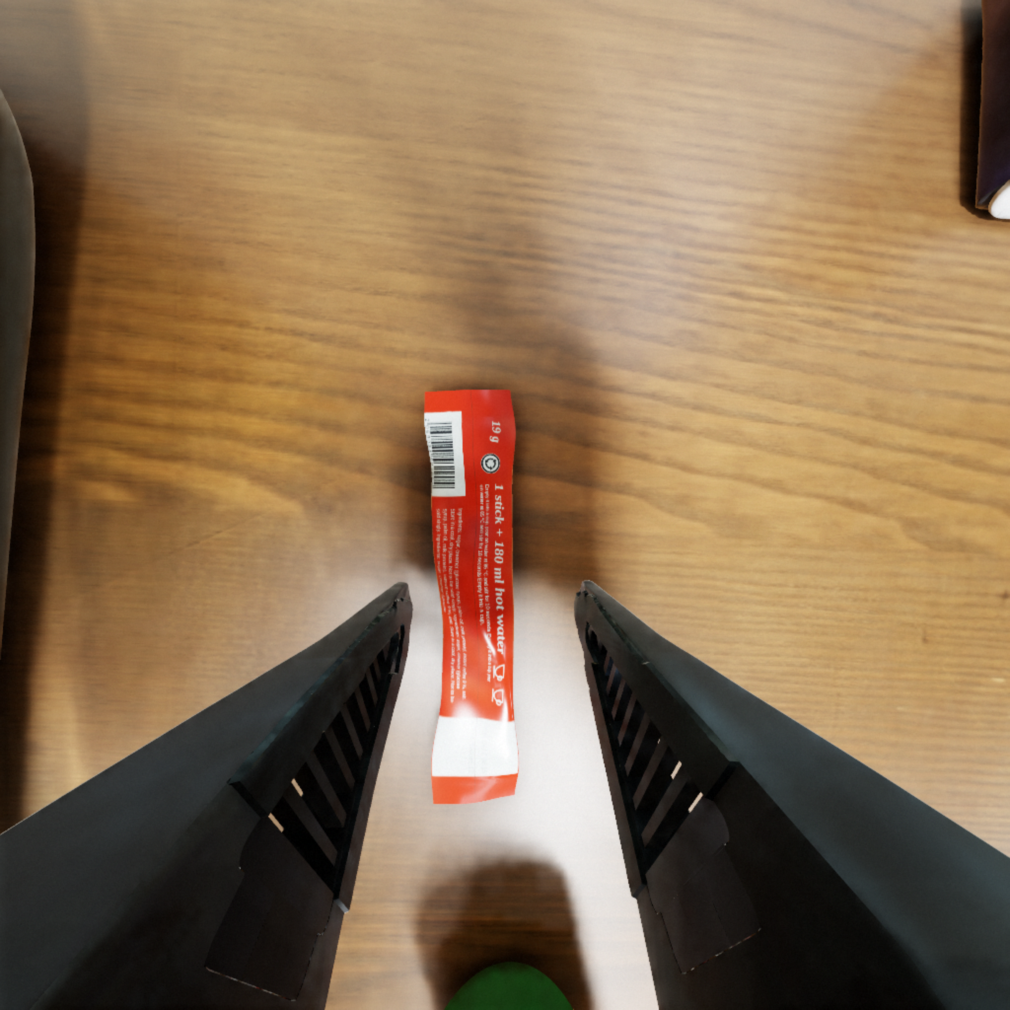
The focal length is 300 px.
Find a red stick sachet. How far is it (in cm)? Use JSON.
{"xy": [481, 740], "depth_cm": 11.3}
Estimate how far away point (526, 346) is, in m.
0.12
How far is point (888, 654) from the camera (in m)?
0.13
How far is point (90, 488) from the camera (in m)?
0.11
